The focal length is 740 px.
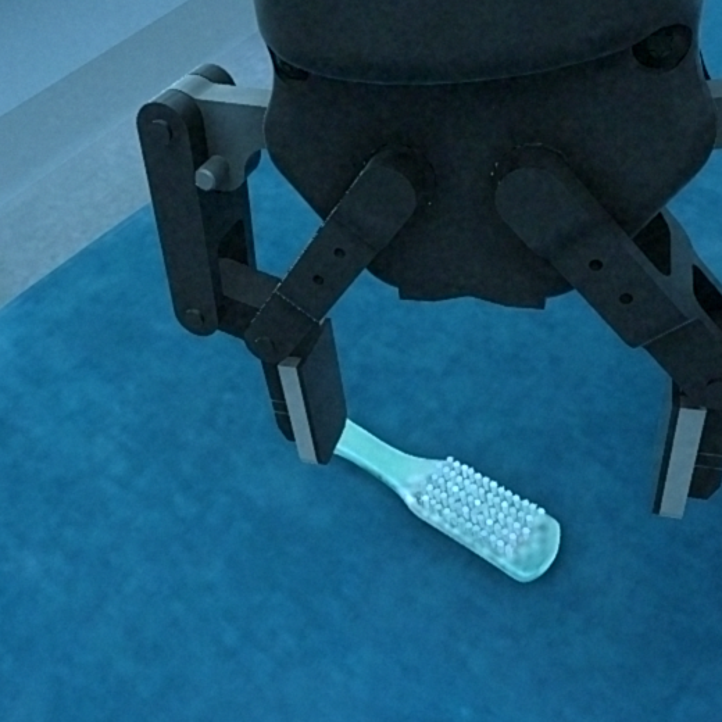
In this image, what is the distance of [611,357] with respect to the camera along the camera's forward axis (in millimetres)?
388

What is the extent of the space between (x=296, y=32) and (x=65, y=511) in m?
0.335

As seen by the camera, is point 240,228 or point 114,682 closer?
point 240,228

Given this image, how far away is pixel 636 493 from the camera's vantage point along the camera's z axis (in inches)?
13.16

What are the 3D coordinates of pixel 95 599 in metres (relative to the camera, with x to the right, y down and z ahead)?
(-0.126, 0.113, 0.346)

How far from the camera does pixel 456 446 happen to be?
368 mm

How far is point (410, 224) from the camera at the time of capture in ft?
0.489

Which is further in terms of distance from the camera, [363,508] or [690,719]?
[363,508]

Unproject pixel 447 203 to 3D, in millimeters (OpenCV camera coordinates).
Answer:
(17, -30, 144)

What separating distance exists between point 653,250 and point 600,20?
66mm

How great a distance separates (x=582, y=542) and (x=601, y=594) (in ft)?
0.081

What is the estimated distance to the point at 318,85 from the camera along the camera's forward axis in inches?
5.38

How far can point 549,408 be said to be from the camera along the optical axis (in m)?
0.374

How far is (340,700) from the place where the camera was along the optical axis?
0.296 metres

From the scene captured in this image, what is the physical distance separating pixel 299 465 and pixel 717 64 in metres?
0.438

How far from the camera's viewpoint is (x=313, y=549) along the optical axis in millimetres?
344

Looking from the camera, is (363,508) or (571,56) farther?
(363,508)

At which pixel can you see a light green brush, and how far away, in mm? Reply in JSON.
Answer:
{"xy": [482, 506], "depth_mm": 327}
